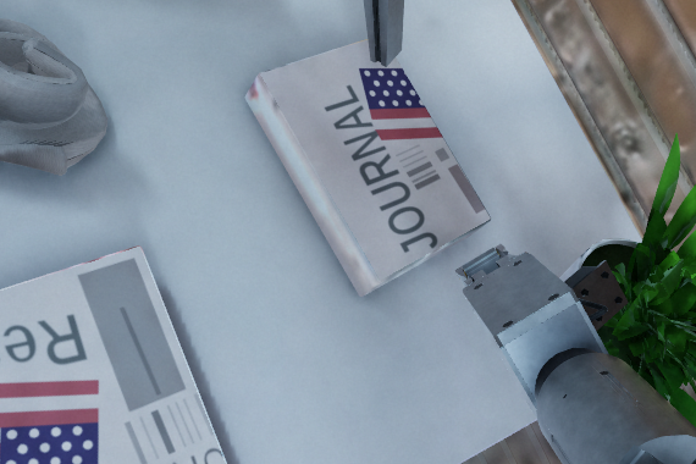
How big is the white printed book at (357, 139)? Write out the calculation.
Real span ≈ 17.1 cm
Opposite edges: (309, 57), (426, 259)
Span in pixels = √((426 − 309)² + (259 − 57)²) = 233 px
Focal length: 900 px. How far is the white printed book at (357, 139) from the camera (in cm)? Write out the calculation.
Depth = focal length × real span ÷ span in pixels = 900 × 17.1 ÷ 233 = 66.1 cm
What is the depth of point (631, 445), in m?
0.295
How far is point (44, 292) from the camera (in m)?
0.516
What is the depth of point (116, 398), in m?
0.512
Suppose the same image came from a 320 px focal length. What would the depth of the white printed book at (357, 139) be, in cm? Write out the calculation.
Depth = focal length × real span ÷ span in pixels = 320 × 17.1 ÷ 233 = 23.5 cm
